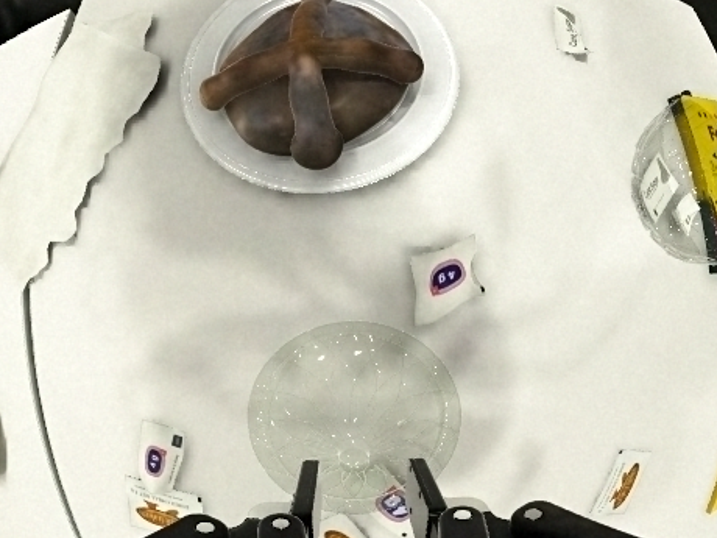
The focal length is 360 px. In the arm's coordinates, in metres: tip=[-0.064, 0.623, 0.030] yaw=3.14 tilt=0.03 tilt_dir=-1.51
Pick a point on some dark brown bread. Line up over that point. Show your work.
Dark brown bread: pixel (287, 78)
Going straight down, the gripper lands at: (360, 448)
Error right in the image: about -0.039 m
Error up in the image: about 0.191 m
Image right, in the arm's axes = (cos(yaw), sin(yaw)) = (cos(3.14), sin(3.14)) = (-1.000, 0.002)
Image up, in the arm's axes = (-sin(yaw), cos(yaw)) = (-0.002, -1.000)
Move = error right * image right + error up * image up = -0.039 * (-1.000, 0.002) + 0.191 * (-0.002, -1.000) = (0.039, -0.191) m
Goal = tip + move = (-0.064, 0.623) + (0.039, -0.191) = (-0.025, 0.432) m
Distance to move = sqrt(0.039^2 + (-0.191)^2) = 0.195 m
Lined up before moving (within 0.02 m)? 0.195 >= 0.02, so no
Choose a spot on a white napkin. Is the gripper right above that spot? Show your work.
White napkin: pixel (58, 120)
Going straight down, the gripper lands at: (360, 448)
Error right in the image: about -0.243 m
Error up in the image: about 0.199 m
Image right, in the arm's axes = (cos(yaw), sin(yaw)) = (cos(3.14), sin(3.14)) = (-1.000, 0.002)
Image up, in the arm's axes = (-sin(yaw), cos(yaw)) = (-0.002, -1.000)
Move = error right * image right + error up * image up = -0.243 * (-1.000, 0.002) + 0.199 * (-0.002, -1.000) = (0.243, -0.199) m
Goal = tip + move = (-0.064, 0.623) + (0.243, -0.199) = (0.179, 0.424) m
Distance to move = sqrt(0.243^2 + (-0.199)^2) = 0.314 m
Lined up (within 0.02 m)? 0.314 >= 0.02, so no
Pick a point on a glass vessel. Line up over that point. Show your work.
Glass vessel: pixel (680, 138)
Going straight down, the gripper lands at: (360, 448)
Error right in the image: about 0.271 m
Error up in the image: about 0.179 m
Image right, in the arm's axes = (cos(yaw), sin(yaw)) = (cos(3.14), sin(3.14)) = (-1.000, 0.002)
Image up, in the arm's axes = (-sin(yaw), cos(yaw)) = (-0.002, -1.000)
Move = error right * image right + error up * image up = 0.271 * (-1.000, 0.002) + 0.179 * (-0.002, -1.000) = (-0.271, -0.178) m
Goal = tip + move = (-0.064, 0.623) + (-0.271, -0.178) = (-0.335, 0.445) m
Distance to move = sqrt((-0.271)^2 + (-0.178)^2) = 0.324 m
Lined up before moving (within 0.02 m)? 0.324 >= 0.02, so no
